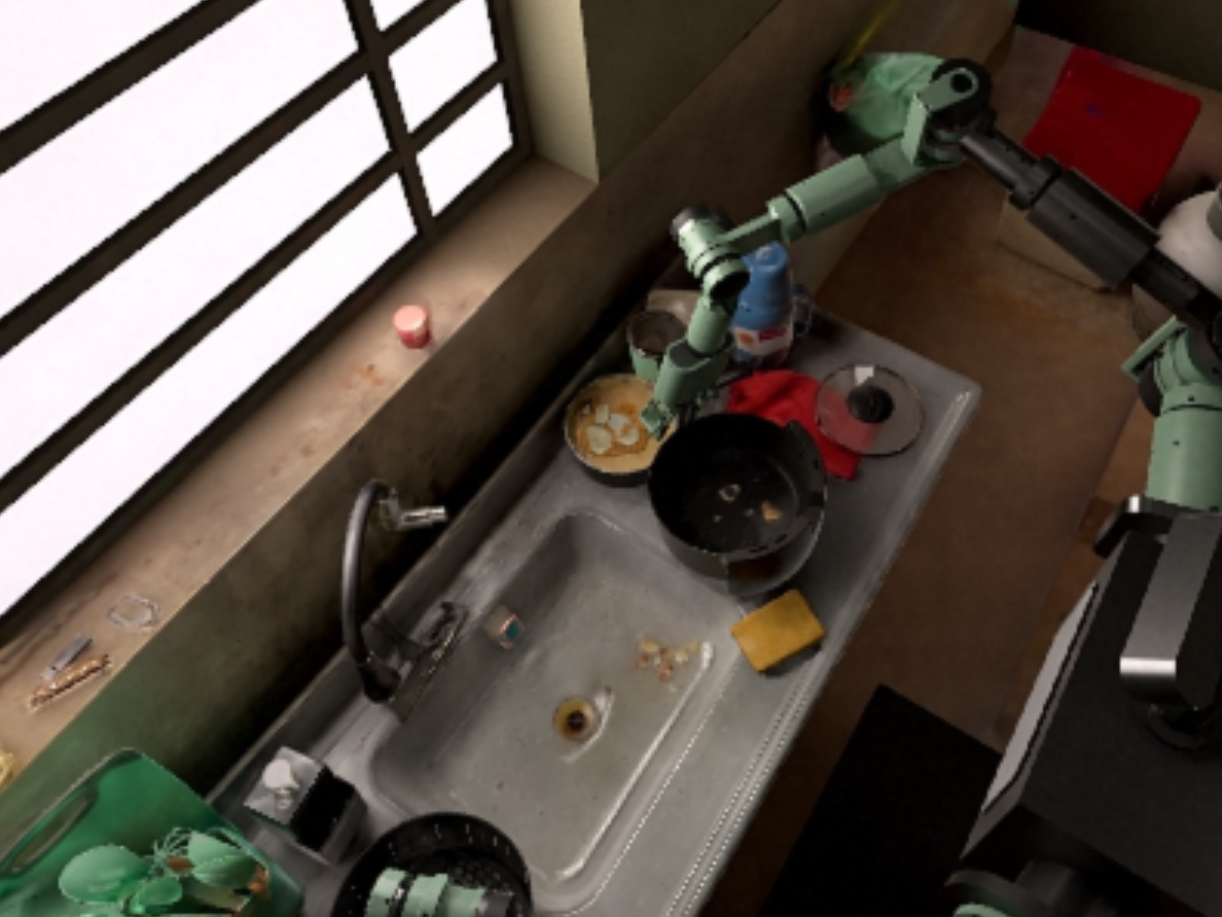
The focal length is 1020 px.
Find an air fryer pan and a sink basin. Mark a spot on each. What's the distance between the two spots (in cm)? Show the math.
Air fryer pan: pixel (726, 480), depth ≈ 152.5 cm
Sink basin: pixel (519, 748), depth ≈ 141.0 cm
Offset across the image ≈ 46.0 cm
Depth offset = 152.5 - 141.0 = 11.5 cm
Straight-line distance = √(offset across the image² + depth offset²) = √(46.0² + 11.5²) = 47.4 cm
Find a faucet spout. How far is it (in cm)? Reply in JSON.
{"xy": [390, 680], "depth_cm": 119.2}
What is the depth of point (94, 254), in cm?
96.6
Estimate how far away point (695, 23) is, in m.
1.530
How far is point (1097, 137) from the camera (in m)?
2.718
